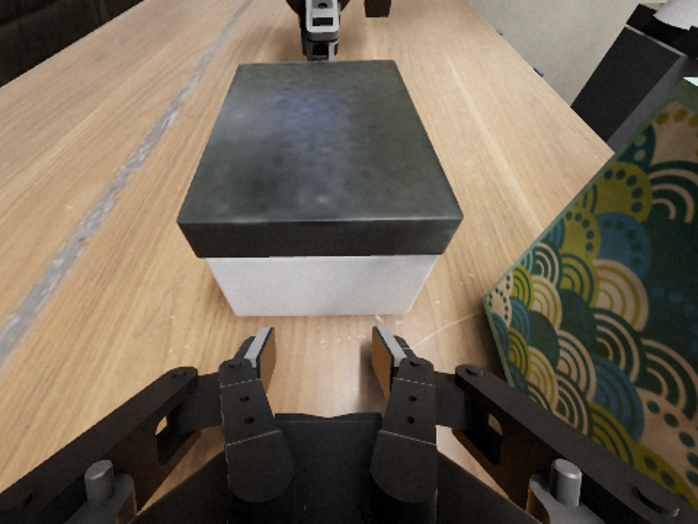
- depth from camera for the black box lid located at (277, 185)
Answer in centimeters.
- The depth of the black box lid located at (277, 185) is 11.9 cm.
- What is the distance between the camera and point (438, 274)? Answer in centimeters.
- Point (438, 274) lies at roughly 20.5 cm from the camera.
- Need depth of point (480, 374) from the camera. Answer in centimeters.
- The z-distance from the camera to point (480, 374) is 10.5 cm.
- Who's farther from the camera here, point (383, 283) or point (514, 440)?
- When point (383, 283) and point (514, 440) are compared by camera distance, the farther is point (383, 283).
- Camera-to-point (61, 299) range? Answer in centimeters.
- The estimated depth of point (61, 299) from the camera is 16.6 cm.
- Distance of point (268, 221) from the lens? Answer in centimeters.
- Relative to the camera, point (268, 221) sits at a depth of 10.7 cm.
